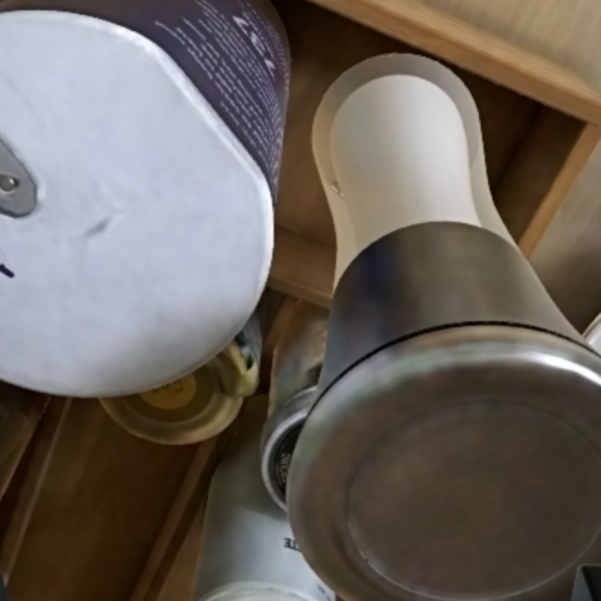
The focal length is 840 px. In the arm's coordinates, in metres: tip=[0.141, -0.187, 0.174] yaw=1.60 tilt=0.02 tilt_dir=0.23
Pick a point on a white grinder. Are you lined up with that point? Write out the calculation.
White grinder: at (383, 121)
Where the gripper would land: (311, 109)
Gap right in the picture: about 0.021 m
Gap up in the picture: about 0.011 m
Picture right, in the arm's axes = (cos(yaw), sin(yaw)) = (cos(1.60), sin(1.60)) = (-0.029, 1.000)
Picture up, in the arm's axes = (-sin(yaw), cos(yaw)) = (-1.000, -0.029)
Move = gap right * picture right + gap up * picture up = 0.021 * (-0.029, 1.000) + 0.011 * (-1.000, -0.029) = (-0.012, 0.021) m
Target = tip + move = (0.141, -0.187) + (-0.012, 0.021) = (0.129, -0.166) m
Distance to move = sqrt((-0.012)^2 + 0.021^2) = 0.024 m
Lined up (within 0.02 m)? 0.024 >= 0.02, so no
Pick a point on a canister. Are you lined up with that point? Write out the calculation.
Canister: at (67, 189)
Where the gripper would land: (311, 109)
Gap right in the picture: about -0.047 m
Gap up in the picture: about 0.024 m (measured parallel to the ground, though from here the point appears below the landing spot)
Picture right, in the arm's axes = (cos(yaw), sin(yaw)) = (cos(1.60), sin(1.60)) = (-0.029, 1.000)
Picture up, in the arm's axes = (-sin(yaw), cos(yaw)) = (-1.000, -0.029)
Move = gap right * picture right + gap up * picture up = -0.047 * (-0.029, 1.000) + 0.024 * (-1.000, -0.029) = (-0.023, -0.048) m
Target = tip + move = (0.141, -0.187) + (-0.023, -0.048) = (0.118, -0.235) m
Distance to move = sqrt((-0.023)^2 + (-0.048)^2) = 0.053 m
Lined up (within 0.02 m)? 0.053 >= 0.02, so no
